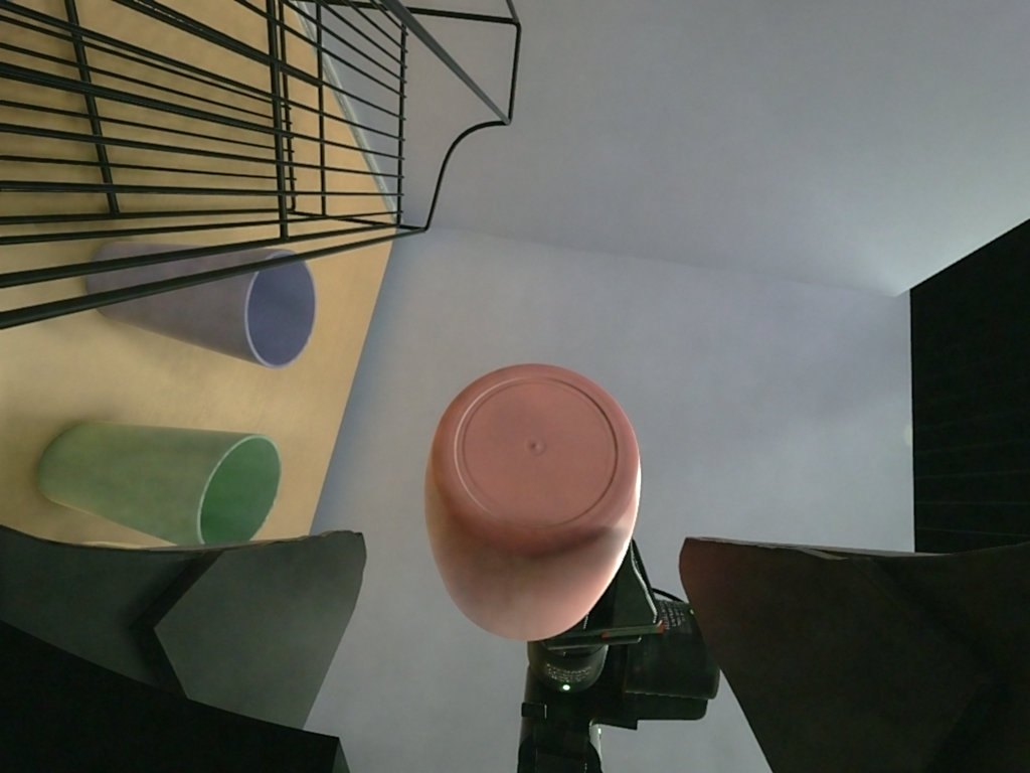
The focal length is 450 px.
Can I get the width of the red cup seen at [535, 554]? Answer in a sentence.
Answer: Measured across, the red cup seen at [535, 554] comes to 55 millimetres.
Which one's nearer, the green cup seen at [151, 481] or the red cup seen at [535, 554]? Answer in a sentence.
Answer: Out of the green cup seen at [151, 481] and the red cup seen at [535, 554], closest to the camera is the red cup.
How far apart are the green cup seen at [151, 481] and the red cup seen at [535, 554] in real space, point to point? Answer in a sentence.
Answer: The real-world distance between the green cup seen at [151, 481] and the red cup seen at [535, 554] is approximately 303 millimetres.
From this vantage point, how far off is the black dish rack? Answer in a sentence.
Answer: The z-distance from the camera to the black dish rack is 170 millimetres.
